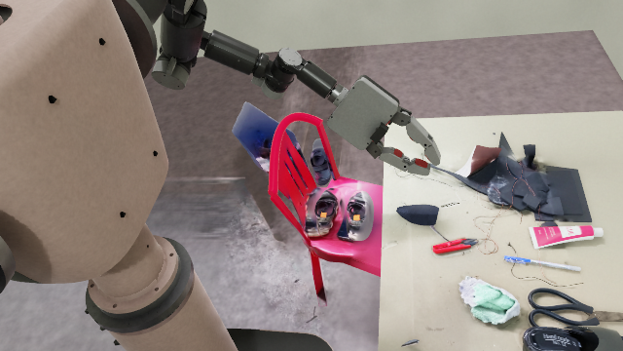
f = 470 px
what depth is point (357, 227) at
142.3 centimetres.

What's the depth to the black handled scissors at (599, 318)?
92.8 centimetres.

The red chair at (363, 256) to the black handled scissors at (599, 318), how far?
64.0 centimetres.

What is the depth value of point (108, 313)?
68.3 centimetres.

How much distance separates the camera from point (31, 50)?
40.6 centimetres.

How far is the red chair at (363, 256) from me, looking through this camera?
142.0 centimetres.

